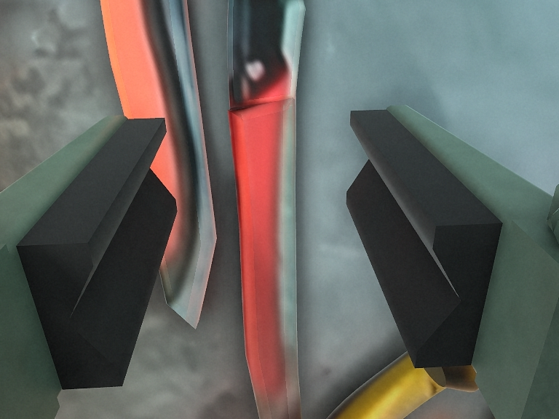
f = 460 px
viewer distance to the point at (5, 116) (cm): 12.3
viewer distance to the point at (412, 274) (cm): 6.7
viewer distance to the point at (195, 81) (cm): 12.0
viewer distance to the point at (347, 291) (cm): 13.3
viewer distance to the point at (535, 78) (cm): 12.8
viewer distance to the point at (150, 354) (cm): 13.3
